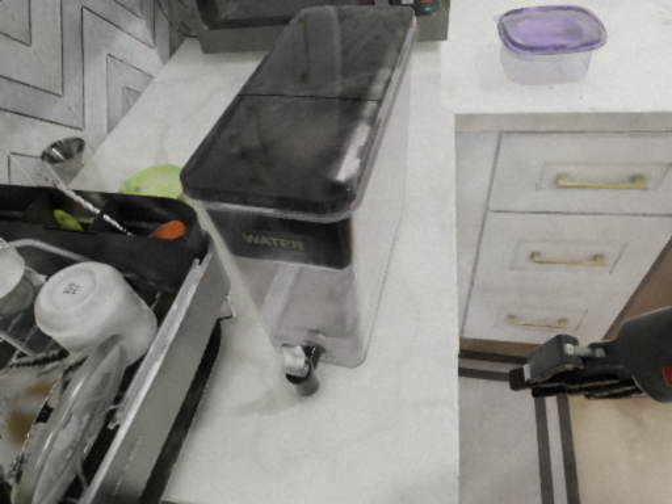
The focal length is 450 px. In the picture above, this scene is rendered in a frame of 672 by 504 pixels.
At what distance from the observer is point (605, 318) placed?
46.15 inches

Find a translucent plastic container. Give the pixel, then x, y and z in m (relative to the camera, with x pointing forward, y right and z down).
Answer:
(519, 63), at (0.781, 0.321, -0.330)

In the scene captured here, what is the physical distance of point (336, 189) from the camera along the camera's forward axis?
0.287m

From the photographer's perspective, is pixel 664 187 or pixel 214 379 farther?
pixel 664 187

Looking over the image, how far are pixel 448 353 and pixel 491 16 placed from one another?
33.20 inches

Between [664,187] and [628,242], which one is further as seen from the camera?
[628,242]

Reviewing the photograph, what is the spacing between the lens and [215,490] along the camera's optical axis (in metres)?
0.420

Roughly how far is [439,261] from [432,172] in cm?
17.4

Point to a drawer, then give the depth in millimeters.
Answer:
(587,326), 1212 millimeters

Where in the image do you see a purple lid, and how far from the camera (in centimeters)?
(591,36), 76.4 centimeters

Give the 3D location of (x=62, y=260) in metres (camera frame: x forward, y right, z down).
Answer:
(0.501, -0.308, 0.010)

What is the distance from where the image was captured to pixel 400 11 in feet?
1.467

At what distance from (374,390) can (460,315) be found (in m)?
0.887

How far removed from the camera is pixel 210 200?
1.014ft

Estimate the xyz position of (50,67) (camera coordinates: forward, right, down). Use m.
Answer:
(0.711, -0.456, -0.295)

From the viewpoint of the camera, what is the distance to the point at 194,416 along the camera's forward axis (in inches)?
18.46

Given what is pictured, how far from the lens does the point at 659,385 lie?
0.353 meters

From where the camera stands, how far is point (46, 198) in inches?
19.28

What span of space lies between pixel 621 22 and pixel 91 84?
3.408ft

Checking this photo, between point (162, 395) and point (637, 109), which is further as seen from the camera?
point (637, 109)

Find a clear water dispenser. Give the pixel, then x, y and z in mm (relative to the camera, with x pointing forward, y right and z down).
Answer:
(328,311), at (396, -6, 53)
